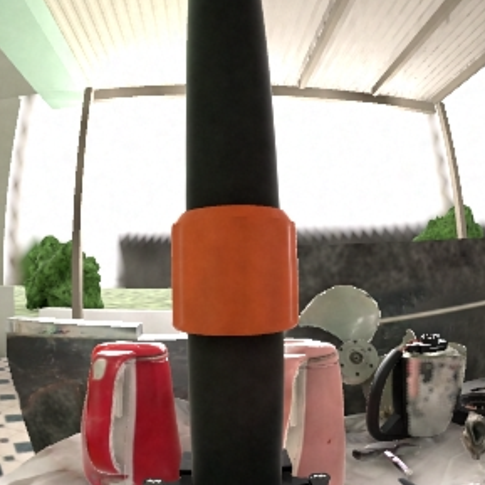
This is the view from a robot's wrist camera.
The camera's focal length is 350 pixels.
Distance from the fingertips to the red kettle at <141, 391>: thirty-four centimetres.
